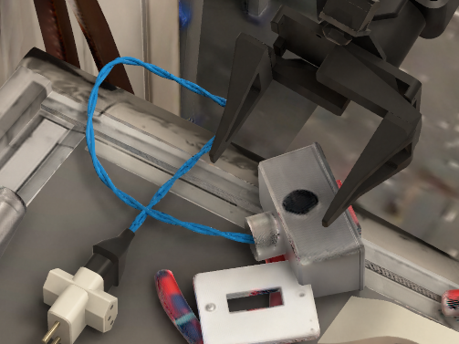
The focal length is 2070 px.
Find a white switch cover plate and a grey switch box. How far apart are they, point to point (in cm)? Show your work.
White switch cover plate: pixel (273, 319), depth ≈ 133.8 cm
Grey switch box: pixel (305, 174), depth ≈ 137.8 cm
Difference across the image ≈ 9.6 cm
Depth difference = 137.8 − 133.8 = 4.0 cm
Distance = √(difference across the image² + depth difference²) = √(9.6² + 4.0²) = 10.4 cm
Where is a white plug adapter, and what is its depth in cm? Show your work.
Position in the image: (63, 287)
Opposite edges: (43, 284), (117, 300)
Size in pixels = √((117 − 43)² + (300 − 284)²) = 76 px
Real size ≈ 4.9 cm
Distance from the camera = focal length × real size ÷ size in pixels = 2070 × 4.9 ÷ 76 = 133.5 cm
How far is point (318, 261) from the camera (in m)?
1.341
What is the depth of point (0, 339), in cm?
134.5
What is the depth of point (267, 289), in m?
1.358
